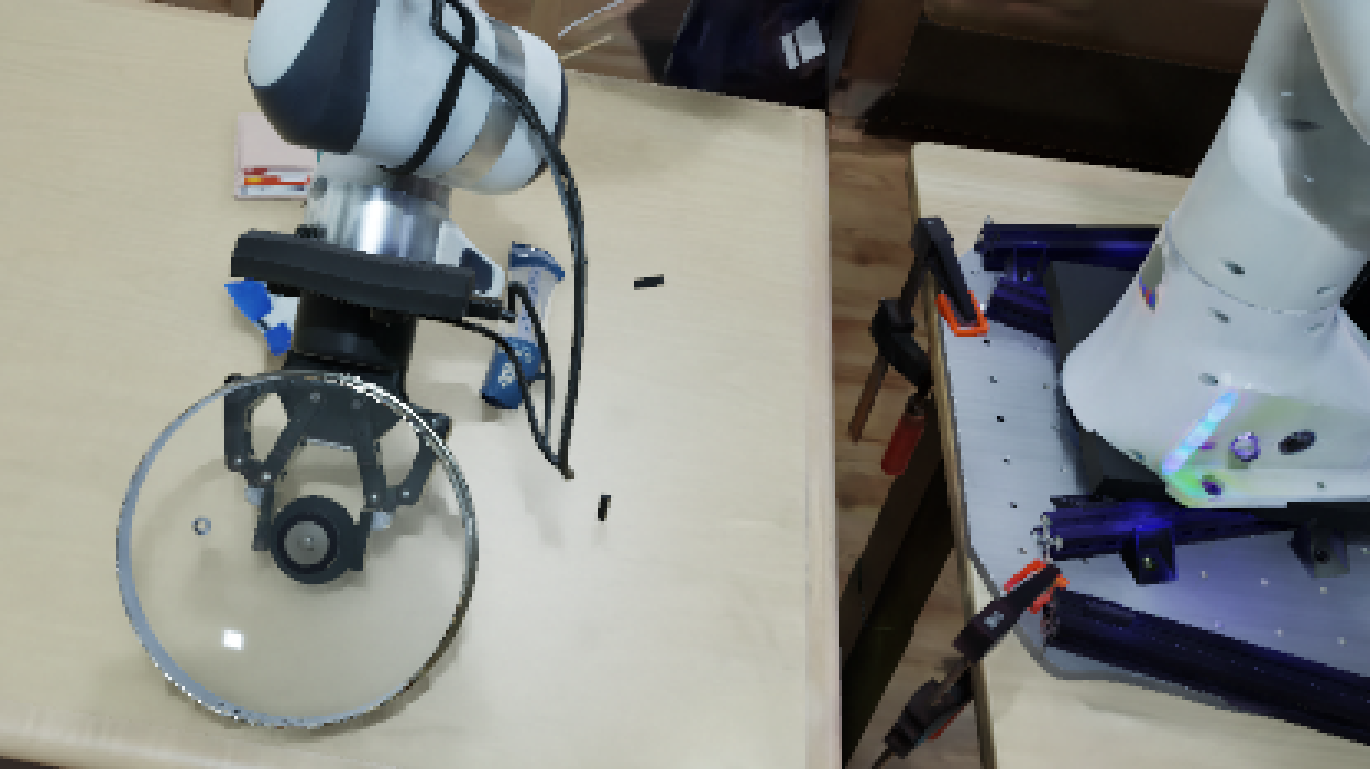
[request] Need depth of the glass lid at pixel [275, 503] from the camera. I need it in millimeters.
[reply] ~870 millimetres
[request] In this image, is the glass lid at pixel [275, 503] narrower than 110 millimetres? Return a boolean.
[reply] False
